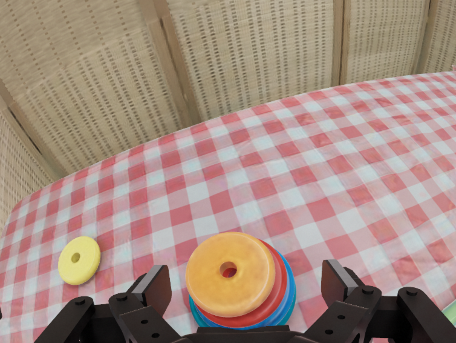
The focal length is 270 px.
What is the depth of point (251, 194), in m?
0.379
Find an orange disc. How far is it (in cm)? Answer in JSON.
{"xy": [213, 264], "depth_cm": 25.6}
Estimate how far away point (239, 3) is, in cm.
56.8
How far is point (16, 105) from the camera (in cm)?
59.6
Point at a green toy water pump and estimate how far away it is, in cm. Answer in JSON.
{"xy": [451, 313], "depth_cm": 21.9}
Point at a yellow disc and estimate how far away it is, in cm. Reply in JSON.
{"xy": [74, 272], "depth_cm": 32.0}
